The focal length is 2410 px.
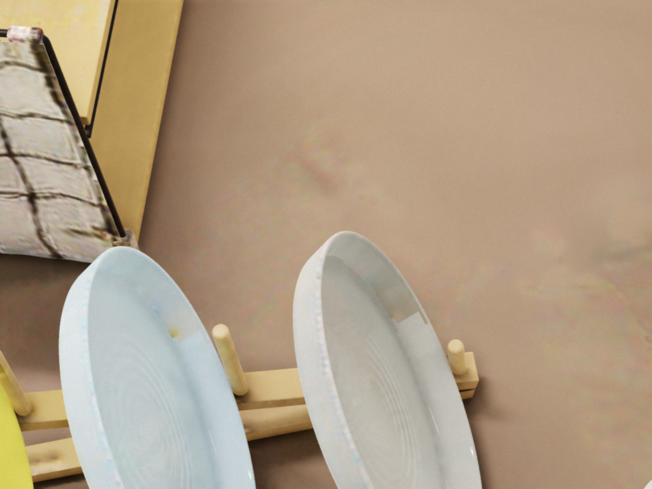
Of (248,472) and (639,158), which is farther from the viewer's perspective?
(639,158)

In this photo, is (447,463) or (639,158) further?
(639,158)

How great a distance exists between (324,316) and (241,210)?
0.202 m

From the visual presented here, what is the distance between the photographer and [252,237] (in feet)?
4.543

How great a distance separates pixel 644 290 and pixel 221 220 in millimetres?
246

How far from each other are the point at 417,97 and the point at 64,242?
22.5cm

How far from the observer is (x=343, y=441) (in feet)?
3.708

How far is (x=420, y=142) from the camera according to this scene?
1401 mm

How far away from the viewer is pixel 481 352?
1.339 meters

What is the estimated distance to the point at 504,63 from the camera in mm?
1418

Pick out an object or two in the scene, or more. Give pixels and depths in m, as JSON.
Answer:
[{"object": "grey plate", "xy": [360, 422], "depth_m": 1.193}, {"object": "blue plate", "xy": [183, 399], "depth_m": 1.259}]

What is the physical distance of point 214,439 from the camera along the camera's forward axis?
127.3 cm

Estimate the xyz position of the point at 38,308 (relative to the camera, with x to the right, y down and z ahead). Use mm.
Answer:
(-165, 37, 1378)

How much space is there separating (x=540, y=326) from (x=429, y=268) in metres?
0.073

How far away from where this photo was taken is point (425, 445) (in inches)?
50.25

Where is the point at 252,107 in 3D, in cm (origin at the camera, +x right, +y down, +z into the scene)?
(-4.3, -8.1, 142.2)

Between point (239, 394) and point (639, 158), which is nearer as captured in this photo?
point (239, 394)

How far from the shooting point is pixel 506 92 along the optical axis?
4.624ft
